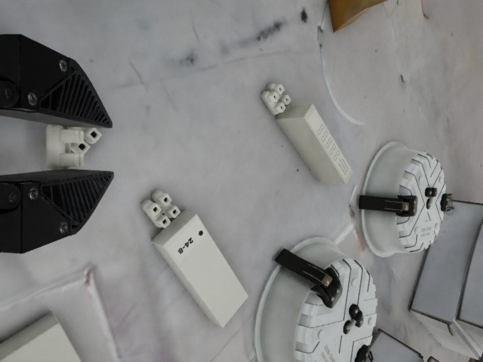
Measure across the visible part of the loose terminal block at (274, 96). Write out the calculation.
True size ≈ 2.6 cm
Opposite edges: (268, 86), (284, 110)
Size in pixels = √((284 - 268)² + (110 - 86)²) = 29 px
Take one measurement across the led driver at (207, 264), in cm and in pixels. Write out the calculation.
True size ≈ 3.8 cm
Opposite edges: (183, 283), (222, 254)
Size in pixels = √((222 - 183)² + (283 - 254)²) = 49 px
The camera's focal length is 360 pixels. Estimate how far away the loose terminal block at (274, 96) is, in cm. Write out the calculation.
Distance = focal length · true size / size in pixels = 360 · 2.6 / 29 = 32.3 cm
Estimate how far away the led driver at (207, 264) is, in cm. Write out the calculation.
Distance = focal length · true size / size in pixels = 360 · 3.8 / 49 = 27.9 cm
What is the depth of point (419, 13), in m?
0.522
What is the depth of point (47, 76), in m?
0.132
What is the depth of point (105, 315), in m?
0.249
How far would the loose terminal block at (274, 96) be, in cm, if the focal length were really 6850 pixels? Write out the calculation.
Distance = focal length · true size / size in pixels = 6850 · 2.6 / 29 = 614.1 cm
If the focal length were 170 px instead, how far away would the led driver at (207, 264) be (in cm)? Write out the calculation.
Distance = focal length · true size / size in pixels = 170 · 3.8 / 49 = 13.2 cm
